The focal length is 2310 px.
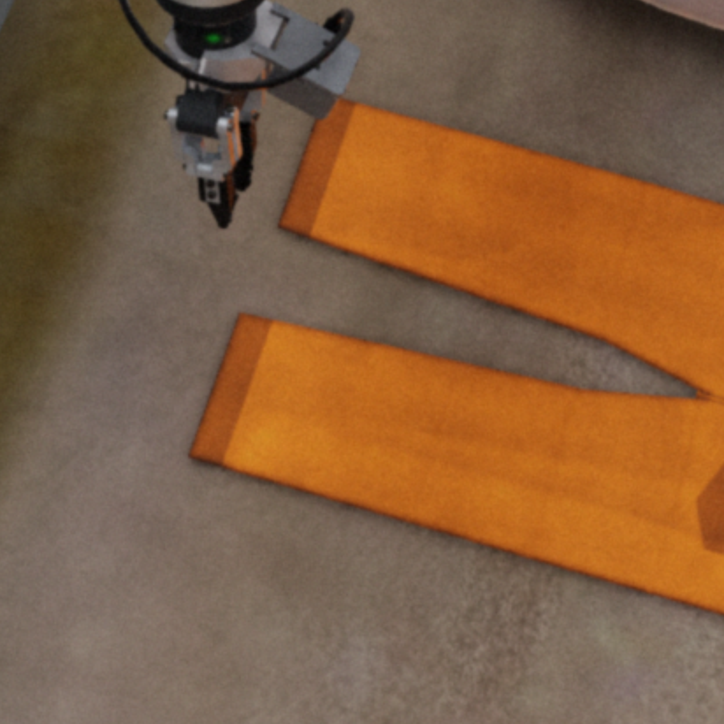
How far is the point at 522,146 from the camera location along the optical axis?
66.47 inches

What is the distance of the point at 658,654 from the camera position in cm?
154.0

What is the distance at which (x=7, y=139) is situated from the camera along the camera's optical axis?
5.509 feet

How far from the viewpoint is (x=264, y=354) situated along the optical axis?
1611mm

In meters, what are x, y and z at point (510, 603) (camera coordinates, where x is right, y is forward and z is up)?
(0.099, 1.550, -0.161)

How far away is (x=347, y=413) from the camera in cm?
159.5

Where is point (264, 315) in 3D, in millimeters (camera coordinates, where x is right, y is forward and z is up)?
(-69, 1629, 33)

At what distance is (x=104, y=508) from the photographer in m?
1.57

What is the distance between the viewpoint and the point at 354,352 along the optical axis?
1.61 metres

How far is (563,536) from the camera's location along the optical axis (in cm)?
156.5

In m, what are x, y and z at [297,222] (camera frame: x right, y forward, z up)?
(-0.046, 1.653, 0.100)

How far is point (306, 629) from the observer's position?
1.54m
